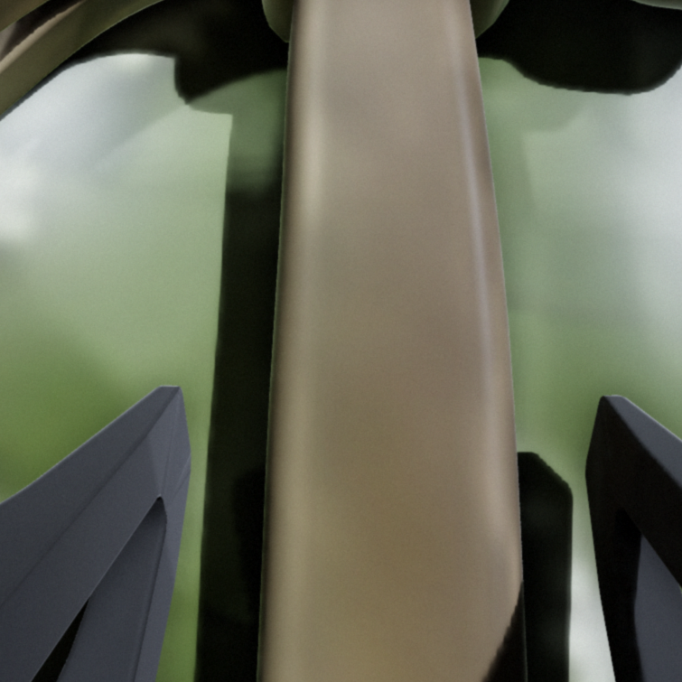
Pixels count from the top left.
> What's the camera's distance to pixel [426, 104]?
(A) 4.4 inches
(B) 2.0 inches
(A) 4.4 inches
> Say the depth of pixel [466, 592].
(A) 4.0 inches
(B) 2.0 inches
(C) 8.0 inches
(A) 4.0 inches
> i need the depth for pixel [639, 508]
(A) 1.7 inches
(B) 3.8 inches
(C) 2.6 inches
(B) 3.8 inches
> From where this photo was taken, how far away is pixel [450, 245]?
(A) 4.2 inches
(B) 2.6 inches
(C) 6.9 inches
(D) 11.2 inches
(A) 4.2 inches
> Let me know the depth of pixel [33, 485].
(A) 5.4 inches
(B) 3.3 inches
(C) 2.1 inches
(B) 3.3 inches
> What's the depth of pixel [380, 233] in this frame?
(A) 3.0 inches
(B) 6.2 inches
(C) 4.3 inches
(C) 4.3 inches
